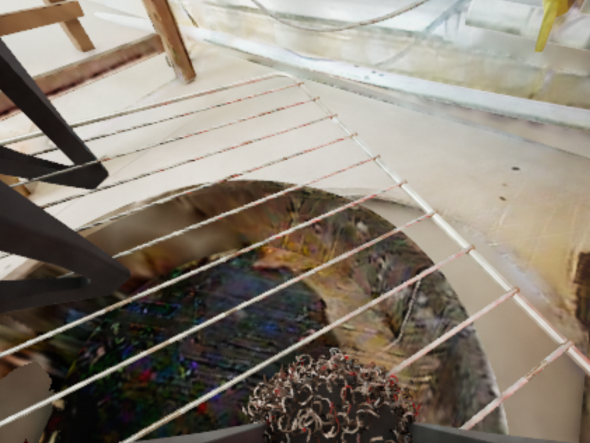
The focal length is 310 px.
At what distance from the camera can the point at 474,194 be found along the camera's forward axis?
43.0 cm

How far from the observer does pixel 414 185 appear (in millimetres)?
450

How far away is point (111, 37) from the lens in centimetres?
86.9

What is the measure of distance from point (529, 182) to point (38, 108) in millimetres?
553

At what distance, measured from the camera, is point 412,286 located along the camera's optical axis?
0.803ft

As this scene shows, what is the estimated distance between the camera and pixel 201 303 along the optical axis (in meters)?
0.304

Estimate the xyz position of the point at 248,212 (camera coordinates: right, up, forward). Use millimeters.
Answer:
(-44, 9, 323)

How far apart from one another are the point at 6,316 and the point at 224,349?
6.46 inches

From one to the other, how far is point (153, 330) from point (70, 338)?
71 millimetres

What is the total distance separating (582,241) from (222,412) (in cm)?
46.4

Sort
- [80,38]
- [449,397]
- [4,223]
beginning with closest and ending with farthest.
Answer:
[4,223] < [449,397] < [80,38]

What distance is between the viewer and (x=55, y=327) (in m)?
0.287

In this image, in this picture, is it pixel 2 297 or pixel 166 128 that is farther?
pixel 166 128

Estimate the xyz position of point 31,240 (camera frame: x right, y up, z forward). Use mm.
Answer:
(-77, -6, 102)

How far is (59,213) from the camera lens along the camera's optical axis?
1.538 ft

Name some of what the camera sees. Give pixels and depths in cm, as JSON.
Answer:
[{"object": "wire rack", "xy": [516, 296], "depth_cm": 11.3}, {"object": "wooden table", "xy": [170, 32], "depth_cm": 61.6}]

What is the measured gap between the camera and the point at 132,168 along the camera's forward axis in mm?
520

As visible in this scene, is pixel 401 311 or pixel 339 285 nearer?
pixel 401 311
